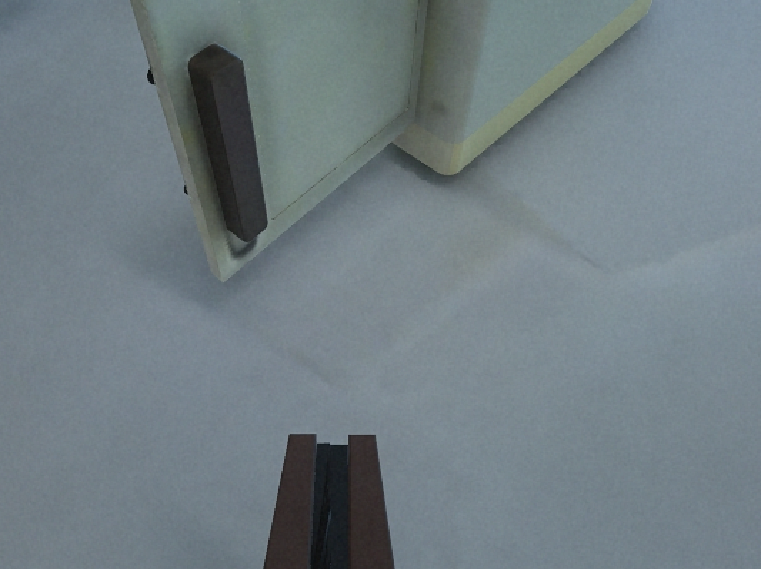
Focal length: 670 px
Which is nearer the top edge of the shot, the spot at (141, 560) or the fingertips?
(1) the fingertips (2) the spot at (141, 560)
(1) the fingertips

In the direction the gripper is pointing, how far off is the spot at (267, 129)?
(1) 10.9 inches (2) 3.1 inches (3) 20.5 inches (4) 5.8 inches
(4) 5.8 inches

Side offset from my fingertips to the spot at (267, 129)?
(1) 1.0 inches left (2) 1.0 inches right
(1) 1.0 inches left

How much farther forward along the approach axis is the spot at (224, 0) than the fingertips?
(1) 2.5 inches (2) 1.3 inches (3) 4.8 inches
(3) 4.8 inches

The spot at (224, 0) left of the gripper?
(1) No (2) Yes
(2) Yes

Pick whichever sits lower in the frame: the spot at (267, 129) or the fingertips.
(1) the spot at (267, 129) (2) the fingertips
(2) the fingertips

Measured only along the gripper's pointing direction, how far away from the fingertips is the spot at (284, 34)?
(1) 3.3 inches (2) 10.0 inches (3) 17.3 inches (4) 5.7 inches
(4) 5.7 inches

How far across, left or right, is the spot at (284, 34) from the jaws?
0.7 inches left

